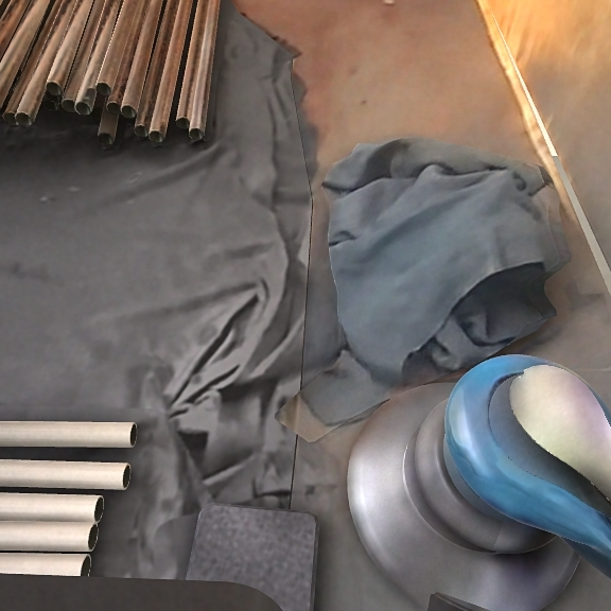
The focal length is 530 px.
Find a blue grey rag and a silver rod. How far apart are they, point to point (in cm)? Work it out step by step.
Blue grey rag: at (475, 243), depth ~ 32.9 cm
Silver rod: at (28, 541), depth ~ 24.4 cm
Difference in the image plane ~ 27.2 cm
Depth difference = 32.9 - 24.4 = 8.5 cm
Straight-line distance = sqrt(difference in the image plane**2 + depth difference**2) = sqrt(27.2**2 + 8.5**2) = 28.5 cm
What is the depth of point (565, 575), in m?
0.26
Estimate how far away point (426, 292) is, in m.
0.33
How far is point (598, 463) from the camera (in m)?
0.20
